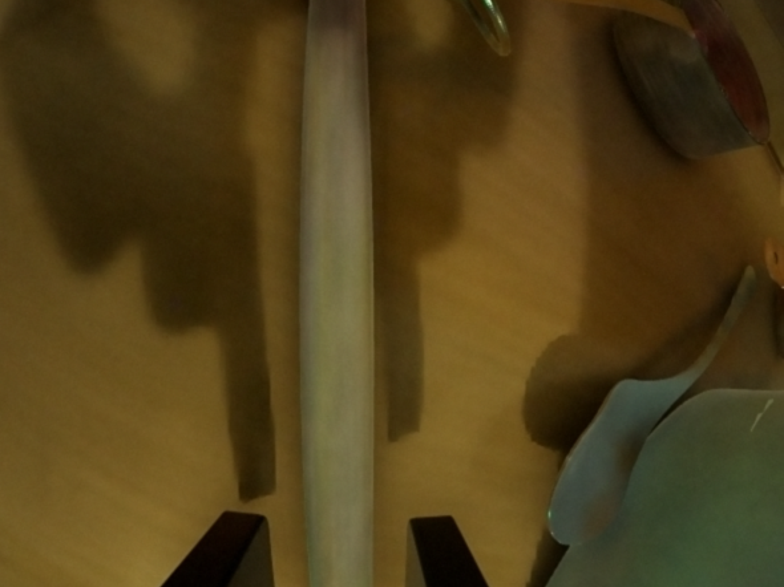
In the tool frame, what's the up/down move from the current aim to the measuring cup @ 671,93?
Answer:
up by 0.109 metres
For the gripper to line up with the silver spoon @ 613,444, what vertical move in the gripper's own frame is needed?
Answer:
up by 0.006 metres
What left/right and up/down correction puts the point at 435,226 dead ahead of the jaws?
Answer:
right by 0.019 metres, up by 0.060 metres
To aim at the point at 572,173, where should the TCP go, across and up or down?
Answer:
right by 0.060 metres, up by 0.079 metres
You're looking through the wrist camera. How would you move to aim straight at the point at 487,323?
Answer:
right by 0.031 metres, up by 0.040 metres
left or right of the jaws: the silver spoon @ 613,444
Answer:
right
What's the along-axis gap between the gripper tips and the silver spoon @ 613,444?
Answer:
approximately 0.036 metres
